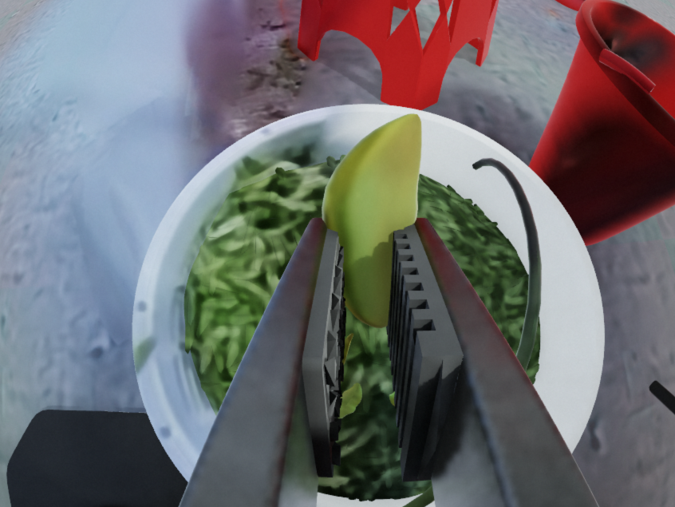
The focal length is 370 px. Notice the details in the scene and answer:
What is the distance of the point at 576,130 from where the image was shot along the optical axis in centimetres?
36.8

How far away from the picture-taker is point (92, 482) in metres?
0.383

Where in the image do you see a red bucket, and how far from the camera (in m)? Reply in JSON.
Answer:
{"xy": [636, 74], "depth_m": 0.233}

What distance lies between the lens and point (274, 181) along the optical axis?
34.6cm

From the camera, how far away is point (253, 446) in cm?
2.4

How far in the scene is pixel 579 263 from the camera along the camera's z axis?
0.276 meters

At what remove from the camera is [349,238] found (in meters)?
0.062

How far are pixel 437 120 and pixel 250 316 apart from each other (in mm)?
254

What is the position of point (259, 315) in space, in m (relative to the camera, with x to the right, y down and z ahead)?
(-0.067, 0.054, 0.309)

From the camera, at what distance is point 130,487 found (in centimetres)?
38.6

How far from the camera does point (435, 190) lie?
0.376 meters

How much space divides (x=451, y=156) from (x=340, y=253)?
32.8 cm

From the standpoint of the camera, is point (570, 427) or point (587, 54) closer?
point (570, 427)

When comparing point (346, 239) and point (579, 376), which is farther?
point (579, 376)

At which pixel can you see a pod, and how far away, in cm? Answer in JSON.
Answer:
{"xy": [362, 181], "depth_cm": 5.8}

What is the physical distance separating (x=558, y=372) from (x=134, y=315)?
36.5cm

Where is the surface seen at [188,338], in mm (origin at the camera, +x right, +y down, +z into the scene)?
(-135, 76, 305)

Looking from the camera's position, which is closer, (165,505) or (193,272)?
(193,272)

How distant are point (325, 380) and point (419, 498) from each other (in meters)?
0.151
